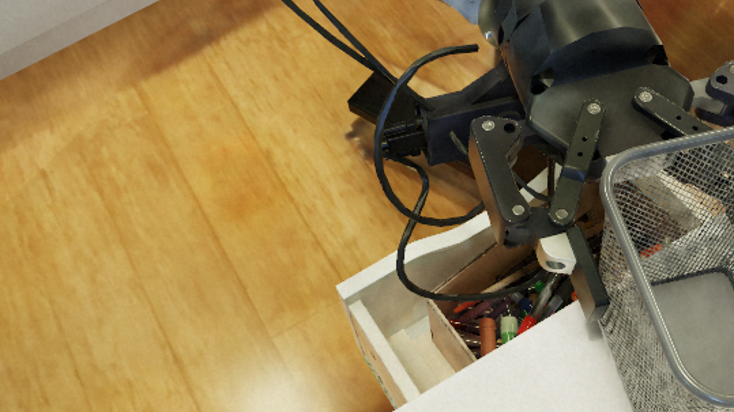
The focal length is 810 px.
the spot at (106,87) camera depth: 5 ft.
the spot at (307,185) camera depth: 4 ft.
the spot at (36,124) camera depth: 5 ft.
